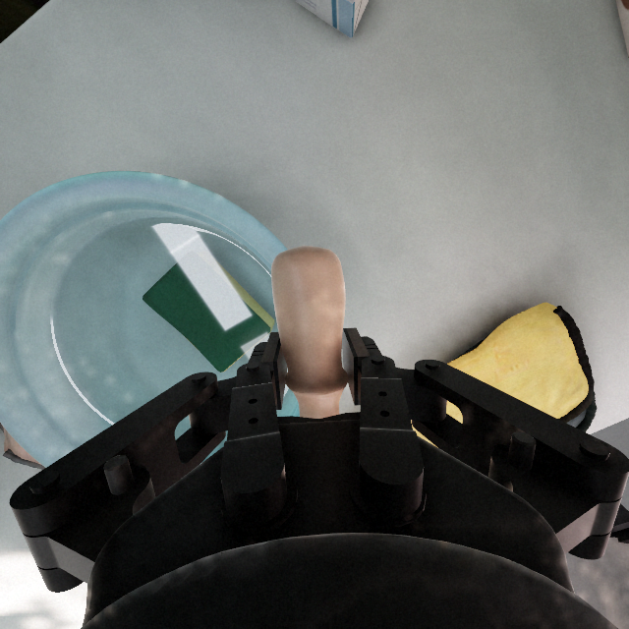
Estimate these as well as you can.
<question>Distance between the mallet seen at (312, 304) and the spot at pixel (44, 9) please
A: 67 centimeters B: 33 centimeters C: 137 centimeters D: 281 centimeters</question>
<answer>B</answer>
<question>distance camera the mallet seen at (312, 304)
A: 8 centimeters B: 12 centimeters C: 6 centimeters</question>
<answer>B</answer>
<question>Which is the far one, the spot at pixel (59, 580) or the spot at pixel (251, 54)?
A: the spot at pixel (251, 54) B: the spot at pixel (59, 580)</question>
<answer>A</answer>
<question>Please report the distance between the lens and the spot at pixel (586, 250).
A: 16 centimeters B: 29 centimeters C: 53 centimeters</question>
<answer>B</answer>
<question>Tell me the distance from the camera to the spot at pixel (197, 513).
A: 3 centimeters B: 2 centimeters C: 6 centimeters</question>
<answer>C</answer>
